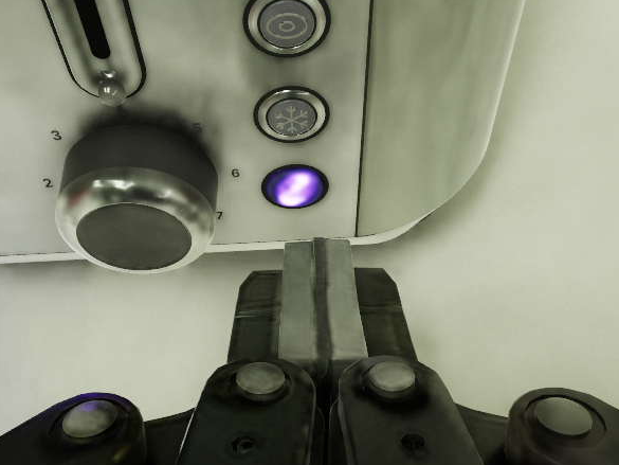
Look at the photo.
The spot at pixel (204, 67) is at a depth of 101 millimetres.
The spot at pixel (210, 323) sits 156 millimetres from the camera.
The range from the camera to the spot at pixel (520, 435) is 68 millimetres.
